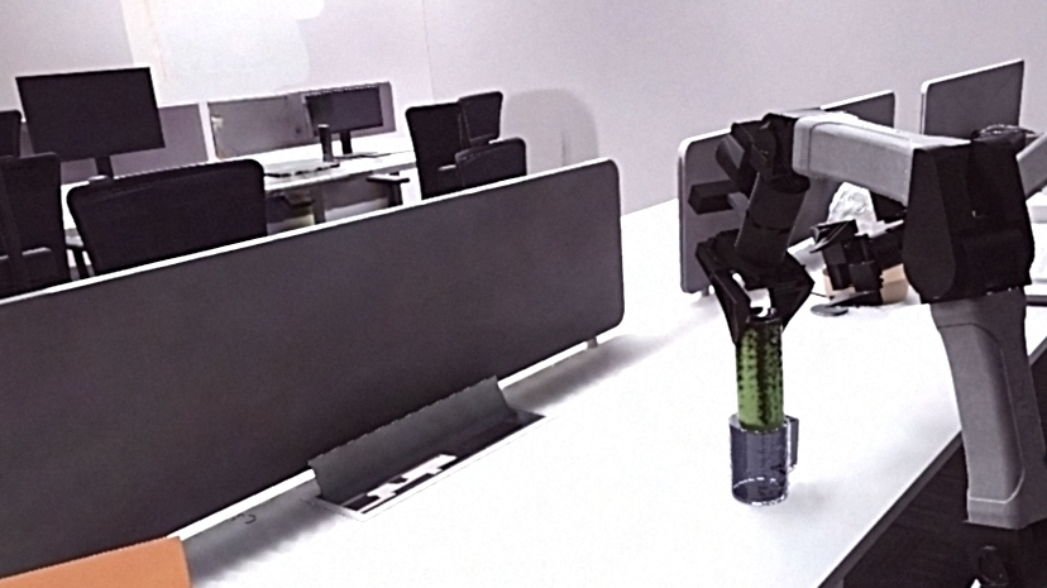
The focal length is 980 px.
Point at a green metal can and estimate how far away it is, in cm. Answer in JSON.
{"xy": [753, 368], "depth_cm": 115.2}
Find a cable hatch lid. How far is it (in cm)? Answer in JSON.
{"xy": [402, 441], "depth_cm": 140.7}
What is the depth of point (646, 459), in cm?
135.1
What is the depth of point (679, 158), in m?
1.967
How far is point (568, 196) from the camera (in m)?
1.709
